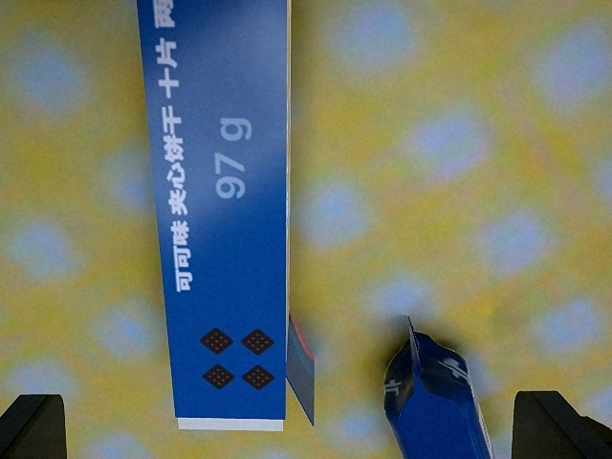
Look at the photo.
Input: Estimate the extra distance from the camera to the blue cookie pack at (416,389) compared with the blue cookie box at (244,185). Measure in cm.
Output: About 5.6 cm
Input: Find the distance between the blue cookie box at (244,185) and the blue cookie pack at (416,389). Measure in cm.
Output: About 12.1 cm
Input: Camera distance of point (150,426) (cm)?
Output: About 38.5 cm
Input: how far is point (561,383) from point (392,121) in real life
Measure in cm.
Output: About 16.1 cm
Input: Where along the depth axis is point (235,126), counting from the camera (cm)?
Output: About 25.4 cm
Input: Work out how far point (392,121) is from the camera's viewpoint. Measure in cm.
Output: About 30.2 cm
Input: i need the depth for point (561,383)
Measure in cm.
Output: About 36.8 cm
